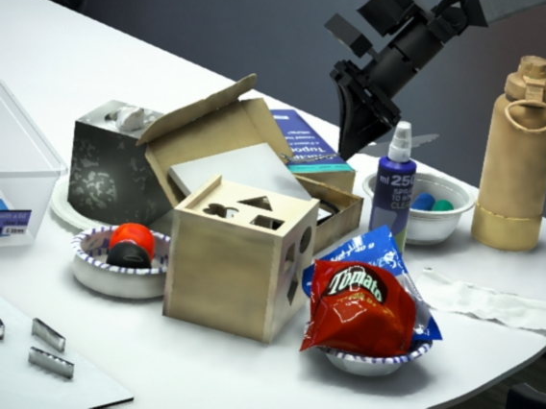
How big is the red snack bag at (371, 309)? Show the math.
True size ≈ 12.5 cm
Opposite edges: (310, 304), (415, 314)
Apparent size = √((415 - 310)² + (314 - 304)²) = 105 px
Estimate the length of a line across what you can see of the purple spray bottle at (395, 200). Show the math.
True size ≈ 5.1 cm
Opposite edges: (372, 197), (411, 203)
Apparent size = √((411 - 372)² + (203 - 197)²) = 39 px
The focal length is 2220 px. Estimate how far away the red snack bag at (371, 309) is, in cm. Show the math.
Distance from the camera = focal length × true size / apparent size = 2220 × 12.5 / 105 = 264.3 cm
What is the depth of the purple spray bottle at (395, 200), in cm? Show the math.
Distance from the camera = focal length × true size / apparent size = 2220 × 5.1 / 39 = 290.3 cm
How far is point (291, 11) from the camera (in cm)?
486.5
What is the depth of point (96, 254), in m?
2.828
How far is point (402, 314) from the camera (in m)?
2.628
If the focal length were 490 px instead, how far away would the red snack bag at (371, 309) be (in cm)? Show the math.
Distance from the camera = focal length × true size / apparent size = 490 × 12.5 / 105 = 58.3 cm
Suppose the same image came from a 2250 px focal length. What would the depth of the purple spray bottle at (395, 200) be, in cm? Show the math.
Distance from the camera = focal length × true size / apparent size = 2250 × 5.1 / 39 = 294.2 cm
